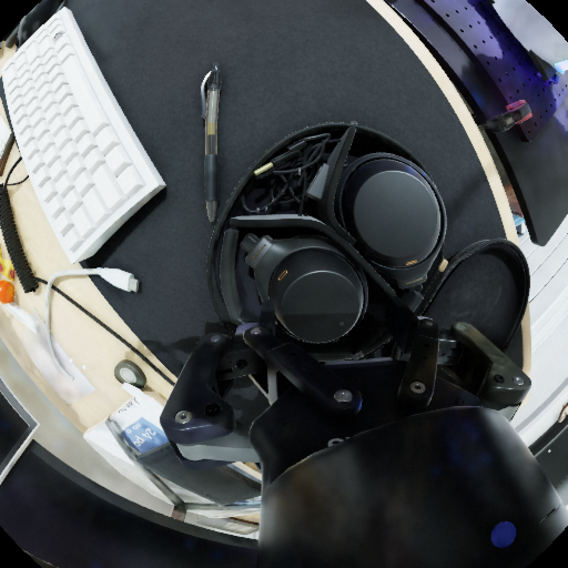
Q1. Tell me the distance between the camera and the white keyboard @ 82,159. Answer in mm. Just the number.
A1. 159

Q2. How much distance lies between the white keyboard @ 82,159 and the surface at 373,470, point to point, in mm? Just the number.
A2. 270

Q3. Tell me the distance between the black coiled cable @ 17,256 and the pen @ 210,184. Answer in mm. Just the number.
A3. 282

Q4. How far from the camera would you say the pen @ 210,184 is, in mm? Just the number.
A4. 186

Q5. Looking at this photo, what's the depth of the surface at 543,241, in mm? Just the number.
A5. 237

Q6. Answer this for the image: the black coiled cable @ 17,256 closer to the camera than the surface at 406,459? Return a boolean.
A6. False

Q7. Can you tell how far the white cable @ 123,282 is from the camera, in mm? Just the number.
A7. 212

